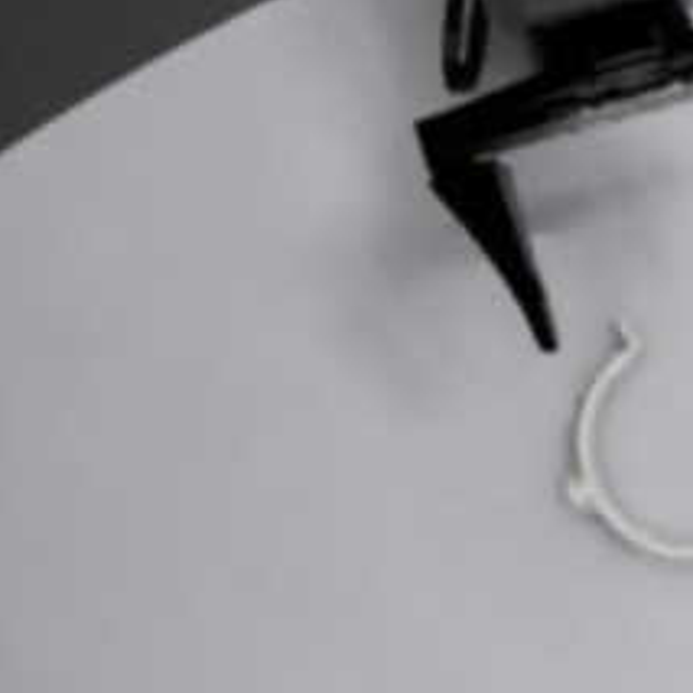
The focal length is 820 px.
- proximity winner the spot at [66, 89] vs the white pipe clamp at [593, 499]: the white pipe clamp at [593, 499]
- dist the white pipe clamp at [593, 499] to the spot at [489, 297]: 12.9cm
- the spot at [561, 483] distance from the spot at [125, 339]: 31.8cm
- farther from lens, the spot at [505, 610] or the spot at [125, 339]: the spot at [125, 339]
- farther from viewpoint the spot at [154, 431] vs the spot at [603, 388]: the spot at [154, 431]
